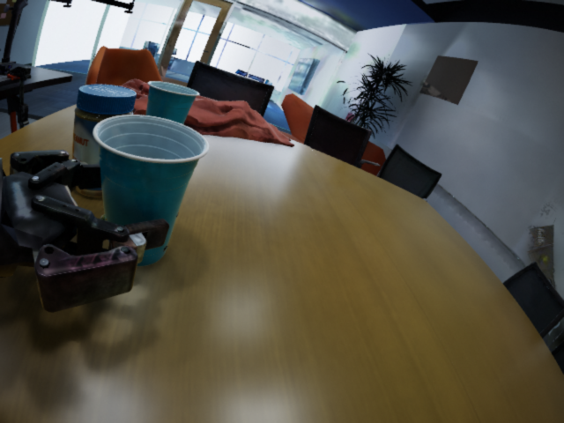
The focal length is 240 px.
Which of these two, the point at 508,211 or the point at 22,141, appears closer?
the point at 22,141

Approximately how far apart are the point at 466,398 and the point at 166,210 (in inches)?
16.24

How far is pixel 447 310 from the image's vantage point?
0.347 meters

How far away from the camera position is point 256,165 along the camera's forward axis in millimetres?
529

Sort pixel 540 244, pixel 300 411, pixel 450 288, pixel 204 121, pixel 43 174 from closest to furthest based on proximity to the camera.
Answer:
1. pixel 43 174
2. pixel 300 411
3. pixel 450 288
4. pixel 204 121
5. pixel 540 244

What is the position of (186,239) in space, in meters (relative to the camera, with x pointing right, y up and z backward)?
(-0.107, -0.031, -0.257)

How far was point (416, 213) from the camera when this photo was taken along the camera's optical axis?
0.816m

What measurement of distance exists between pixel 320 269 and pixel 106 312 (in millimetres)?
252

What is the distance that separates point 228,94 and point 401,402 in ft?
4.581

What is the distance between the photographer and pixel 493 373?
23.4 centimetres

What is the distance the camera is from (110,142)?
0.542 feet

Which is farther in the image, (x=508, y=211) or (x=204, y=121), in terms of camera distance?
(x=508, y=211)

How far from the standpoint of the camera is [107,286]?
0.102 metres

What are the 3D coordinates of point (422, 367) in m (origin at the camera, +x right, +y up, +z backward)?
(0.171, -0.190, -0.220)

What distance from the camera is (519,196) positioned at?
1.113 meters

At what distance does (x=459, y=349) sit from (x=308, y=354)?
0.903ft

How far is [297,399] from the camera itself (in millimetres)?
153

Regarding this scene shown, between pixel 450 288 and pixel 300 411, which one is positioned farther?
pixel 450 288

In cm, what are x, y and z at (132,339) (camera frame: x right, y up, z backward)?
(-11.1, -9.6, -14.1)

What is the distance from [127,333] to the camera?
142mm

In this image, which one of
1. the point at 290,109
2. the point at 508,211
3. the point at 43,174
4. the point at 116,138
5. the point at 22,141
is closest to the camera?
the point at 43,174

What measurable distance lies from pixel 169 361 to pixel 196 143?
179 millimetres

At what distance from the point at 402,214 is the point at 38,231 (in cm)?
81.1
